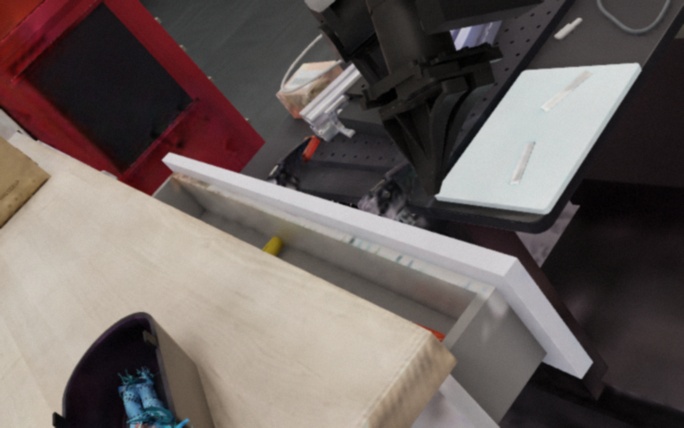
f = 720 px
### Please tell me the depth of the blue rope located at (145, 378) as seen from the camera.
The z-distance from the camera to the blue rope located at (145, 378) is 600 mm.

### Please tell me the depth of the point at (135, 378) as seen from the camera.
The z-distance from the camera to the point at (135, 378) is 615 mm.

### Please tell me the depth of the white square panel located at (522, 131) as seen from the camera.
The z-distance from the camera to the white square panel located at (522, 131) is 764 mm.

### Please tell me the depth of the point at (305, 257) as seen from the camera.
The z-distance from the camera to the point at (305, 257) is 911 mm.

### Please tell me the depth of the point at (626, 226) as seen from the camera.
The z-distance from the camera to the point at (626, 226) is 1417 mm.

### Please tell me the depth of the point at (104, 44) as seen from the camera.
The z-distance from the camera to the point at (104, 44) is 1896 mm.

